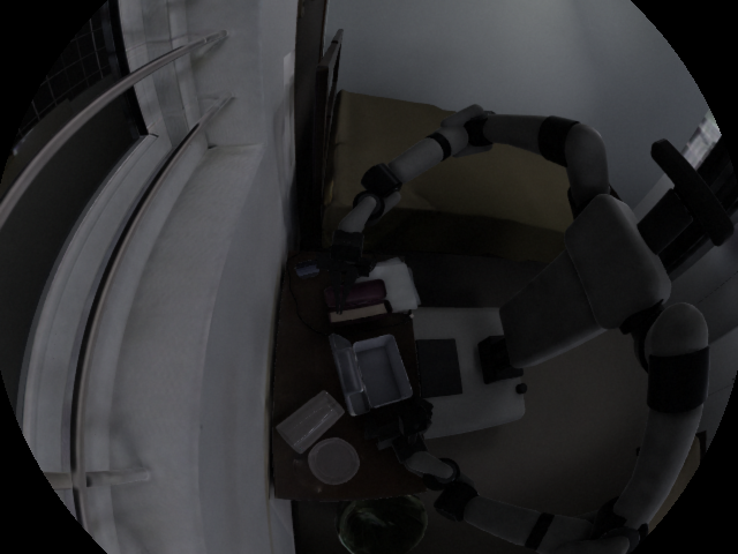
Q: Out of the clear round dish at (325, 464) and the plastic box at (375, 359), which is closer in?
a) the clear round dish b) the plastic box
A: a)
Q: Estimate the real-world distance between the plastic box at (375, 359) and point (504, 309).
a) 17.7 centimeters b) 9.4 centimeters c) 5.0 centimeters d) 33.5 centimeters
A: d)
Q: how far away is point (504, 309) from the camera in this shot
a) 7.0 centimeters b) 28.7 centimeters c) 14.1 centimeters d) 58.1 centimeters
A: d)
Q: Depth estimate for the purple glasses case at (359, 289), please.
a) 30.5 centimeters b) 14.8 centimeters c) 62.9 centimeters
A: c)
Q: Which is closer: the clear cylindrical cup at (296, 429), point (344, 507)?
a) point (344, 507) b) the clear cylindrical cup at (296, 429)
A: b)
